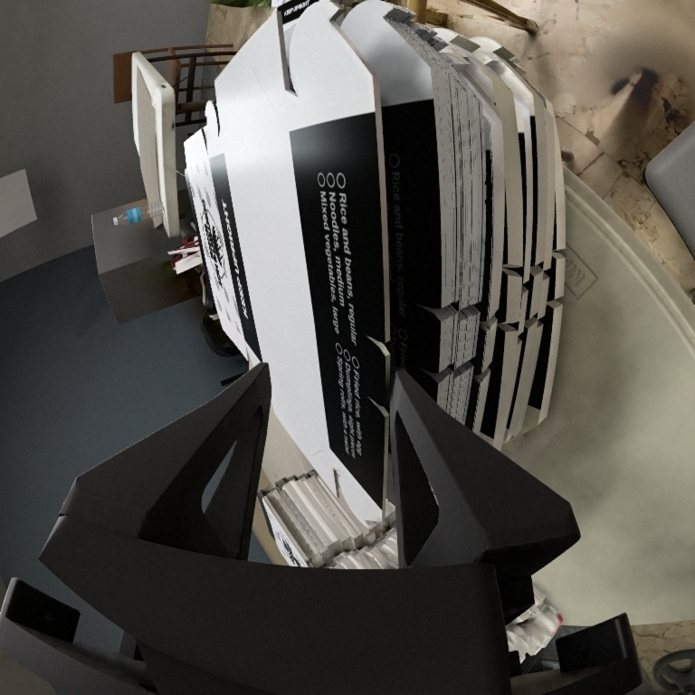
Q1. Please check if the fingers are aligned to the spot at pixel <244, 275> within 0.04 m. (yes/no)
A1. no

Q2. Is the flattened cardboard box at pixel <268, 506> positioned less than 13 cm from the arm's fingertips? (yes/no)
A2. no

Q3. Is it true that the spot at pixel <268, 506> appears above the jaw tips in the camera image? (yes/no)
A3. No.

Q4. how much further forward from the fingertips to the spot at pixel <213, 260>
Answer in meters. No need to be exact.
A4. 0.22 m or so.

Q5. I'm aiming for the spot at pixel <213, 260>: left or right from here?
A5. I'd say left.

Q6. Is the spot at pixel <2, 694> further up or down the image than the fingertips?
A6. The spot at pixel <2, 694> is further down in the image.

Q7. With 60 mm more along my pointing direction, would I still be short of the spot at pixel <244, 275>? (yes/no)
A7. yes

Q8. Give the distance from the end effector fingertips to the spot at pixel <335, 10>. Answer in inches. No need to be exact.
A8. The gap is 5 in.

